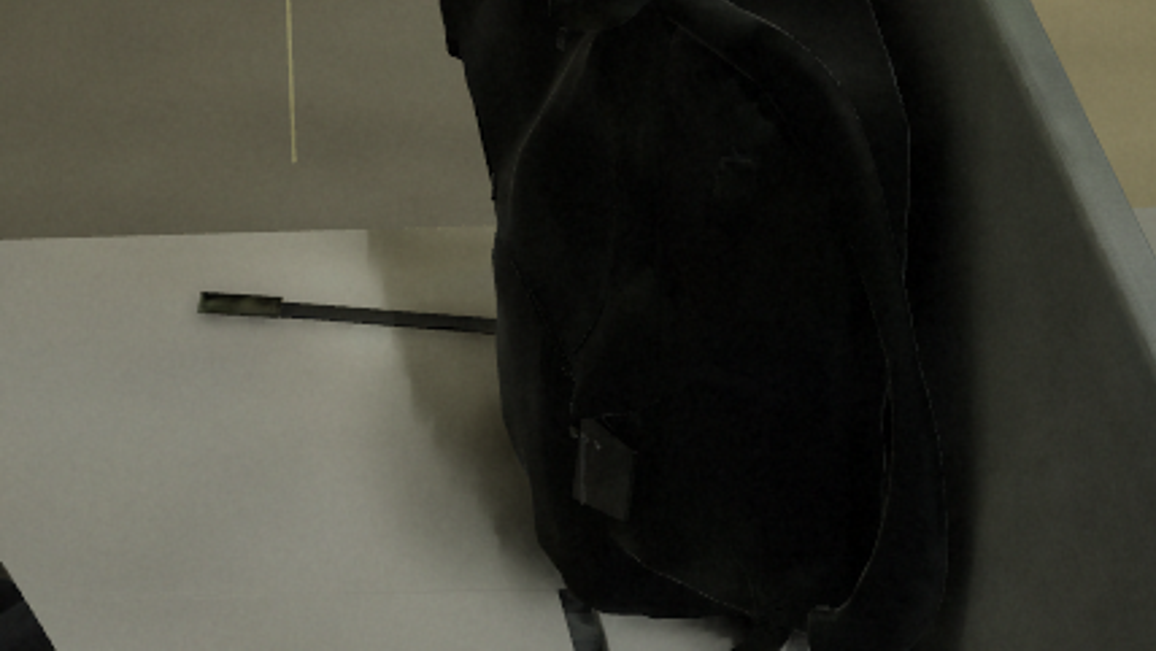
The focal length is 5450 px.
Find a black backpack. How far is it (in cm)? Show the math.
Pixel: (684, 441)
Opposite edges: (532, 503), (882, 41)
Size in the image = √((882 − 532)² + (503 − 41)²) = 580 px
Real size ≈ 33.4 cm
Distance = focal length × real size / size in the image = 5450 × 33.4 / 580 = 313.8 cm
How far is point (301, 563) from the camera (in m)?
3.015
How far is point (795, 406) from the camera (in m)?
2.876
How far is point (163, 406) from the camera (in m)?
3.148
